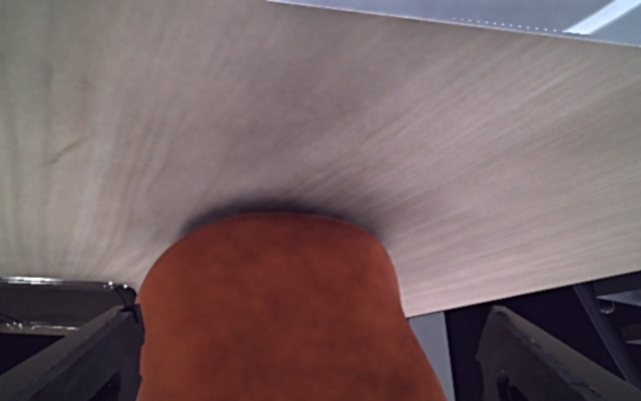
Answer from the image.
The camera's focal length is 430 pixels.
Lateral offset, tool tip to the spot at pixel (45, 172)? Answer in mm. Return JSON. Use signs: + is right.
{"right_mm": -82}
How far is it, along the gripper's heading, from the fingertips to the spot at pixel (45, 172)? Answer in mm. Return JSON.
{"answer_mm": 48}
Which side would I find the spot at pixel (602, 120) on relative to my fingers, left or right? Return JSON.
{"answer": "right"}
For a straight-on approach to the spot at pixel (226, 50), what lateral and vertical repositioning does the gripper need first? Answer in mm. Return JSON. Use signs: + is right and up.
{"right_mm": -17, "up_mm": 58}
How far in front of the tool tip does the spot at pixel (226, 50) sit along the gripper's pointing direction, ignoring sideways offset? Answer in mm. Return JSON.
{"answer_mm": 18}
